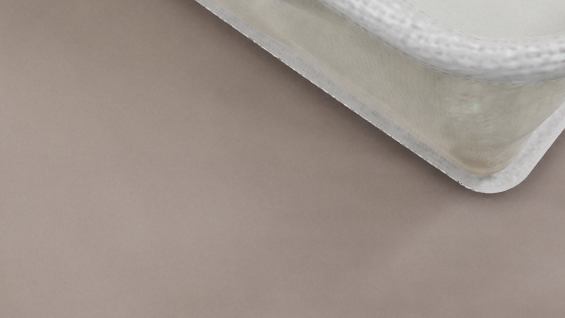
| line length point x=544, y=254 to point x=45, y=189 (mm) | 168 |
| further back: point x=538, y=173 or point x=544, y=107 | point x=538, y=173 |
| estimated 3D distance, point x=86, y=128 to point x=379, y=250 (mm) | 110 |
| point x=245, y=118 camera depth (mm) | 261 |
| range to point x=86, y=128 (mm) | 272 |
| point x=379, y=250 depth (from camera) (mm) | 246 |
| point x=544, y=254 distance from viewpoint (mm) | 236 |
